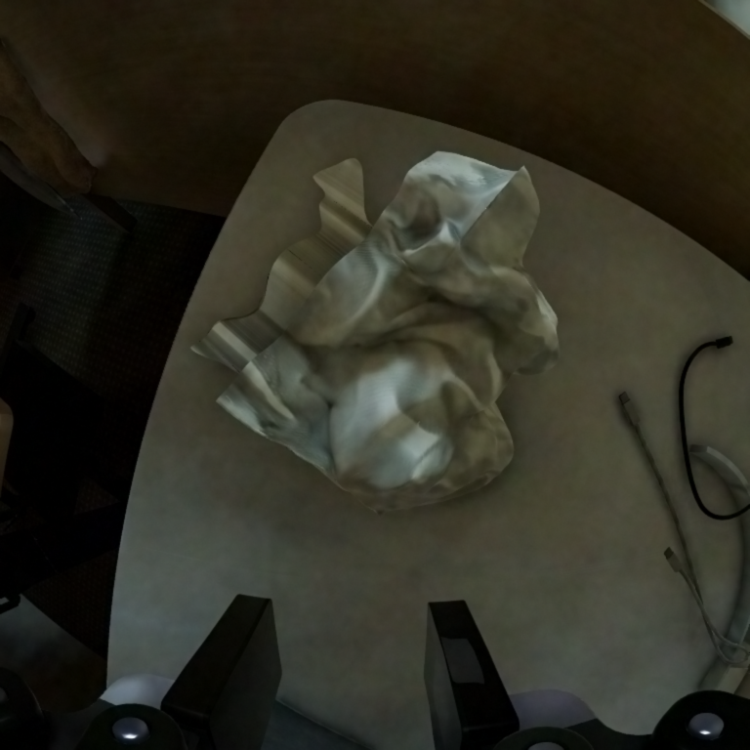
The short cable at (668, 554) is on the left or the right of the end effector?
Right.
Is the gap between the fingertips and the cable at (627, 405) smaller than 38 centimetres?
Yes.
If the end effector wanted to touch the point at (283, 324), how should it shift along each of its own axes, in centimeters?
4.9 centimetres to the left, 9.8 centimetres up, 14.9 centimetres forward.
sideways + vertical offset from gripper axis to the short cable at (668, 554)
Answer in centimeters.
25.6 centimetres to the right, 8.4 centimetres down.
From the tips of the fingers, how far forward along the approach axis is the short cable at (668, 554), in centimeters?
17.7 centimetres.
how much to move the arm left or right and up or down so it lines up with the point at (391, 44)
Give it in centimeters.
2.1 centimetres to the right, 39.3 centimetres up.
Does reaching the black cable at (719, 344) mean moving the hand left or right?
Right.
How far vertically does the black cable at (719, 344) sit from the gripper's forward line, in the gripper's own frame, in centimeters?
9.8 centimetres up.
